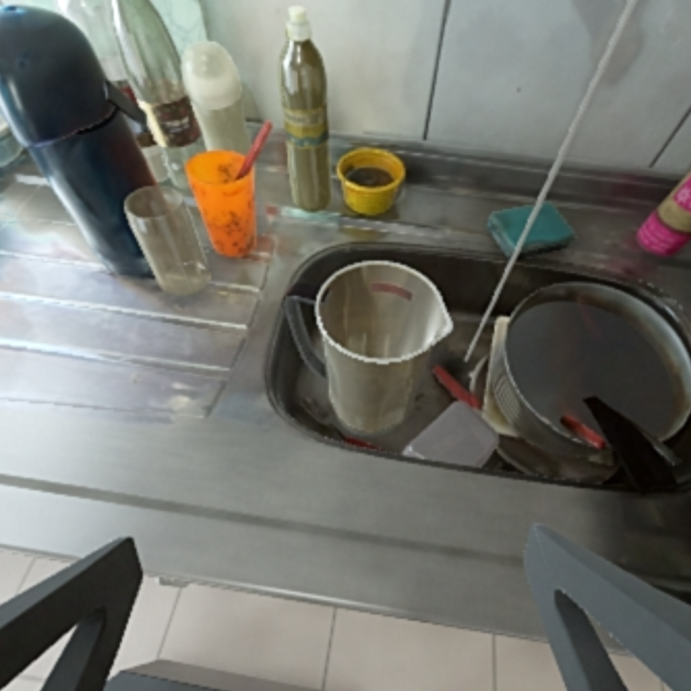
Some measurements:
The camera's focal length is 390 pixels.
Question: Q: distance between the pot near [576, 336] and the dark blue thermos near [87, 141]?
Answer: About 0.633 m, straight-line.

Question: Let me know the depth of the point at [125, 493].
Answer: 0.402 m.

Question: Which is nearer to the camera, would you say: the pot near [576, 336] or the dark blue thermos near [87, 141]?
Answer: I'd say the dark blue thermos.

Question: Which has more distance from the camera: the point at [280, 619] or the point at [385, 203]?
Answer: Probably the point at [280, 619].

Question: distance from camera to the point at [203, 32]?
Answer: Somewhere near 0.578 m.

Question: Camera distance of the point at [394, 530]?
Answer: The point at [394, 530] sits about 0.377 m away.

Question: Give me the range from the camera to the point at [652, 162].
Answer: It's roughly 0.615 m from the lens.

